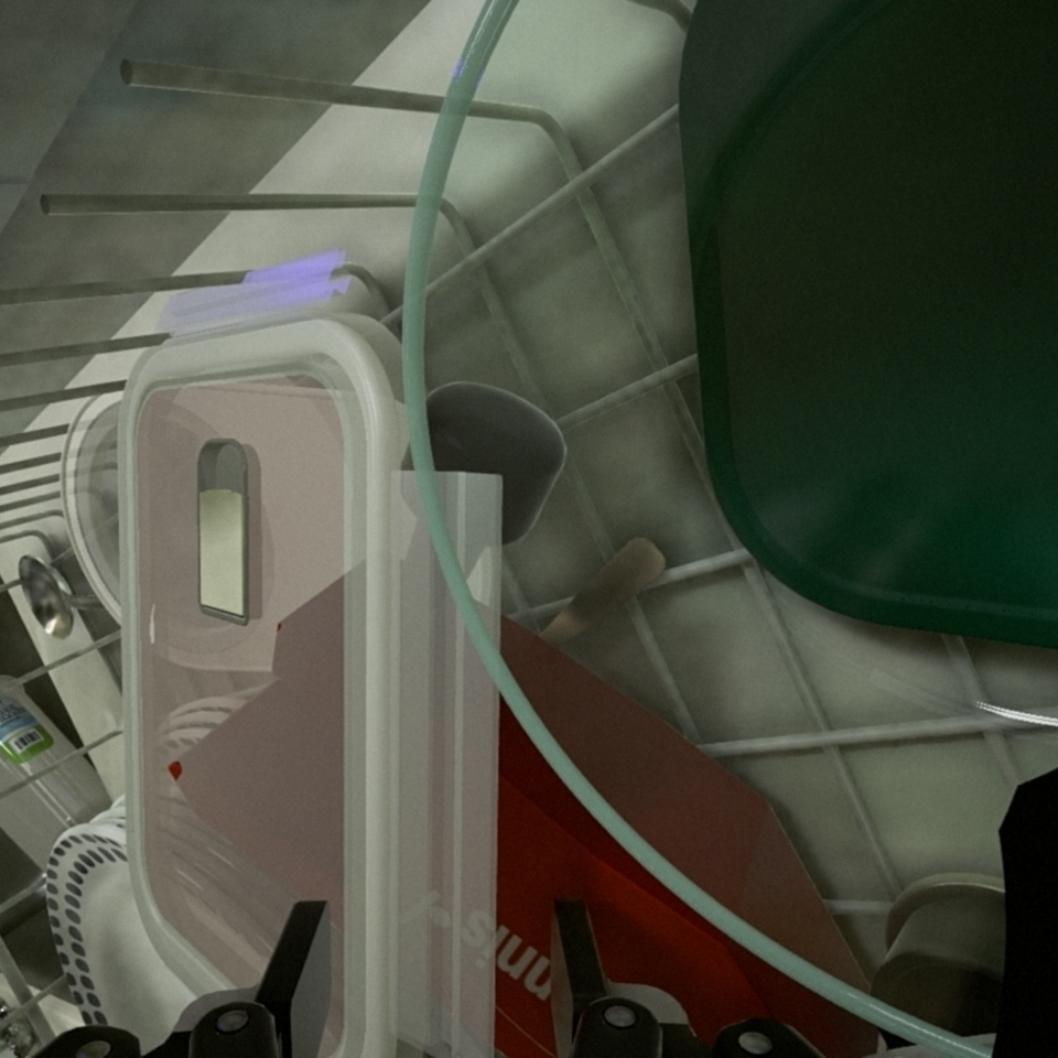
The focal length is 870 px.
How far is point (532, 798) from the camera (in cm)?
17.9
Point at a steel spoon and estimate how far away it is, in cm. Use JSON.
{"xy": [42, 587], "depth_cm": 43.6}
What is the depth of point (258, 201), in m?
0.17
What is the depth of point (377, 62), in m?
0.21
